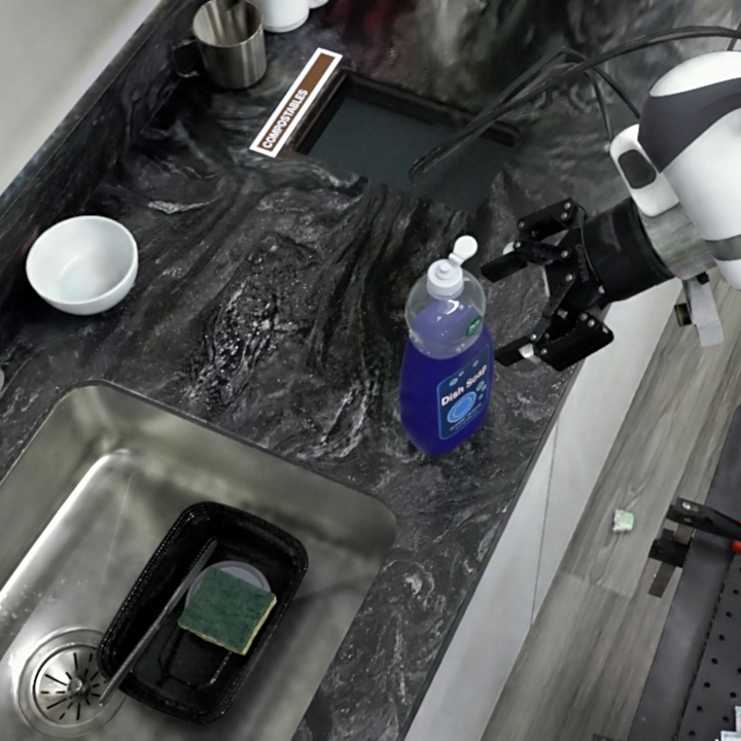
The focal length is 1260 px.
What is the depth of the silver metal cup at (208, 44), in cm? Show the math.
Real span ≈ 10.8 cm
Edges: (172, 44), (264, 44)
Span in the image = 264 − 172 = 92 px
Depth = focal length × real span / span in the image = 1260 × 10.8 / 92 = 147.9 cm
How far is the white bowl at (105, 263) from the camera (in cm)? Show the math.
Real span ≈ 12.0 cm
Edges: (26, 265), (137, 265)
Span in the image = 137 − 26 = 111 px
Depth = focal length × real span / span in the image = 1260 × 12.0 / 111 = 136.2 cm
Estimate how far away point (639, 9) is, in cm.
160.2
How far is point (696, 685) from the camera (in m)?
1.205
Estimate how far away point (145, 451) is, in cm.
143.2
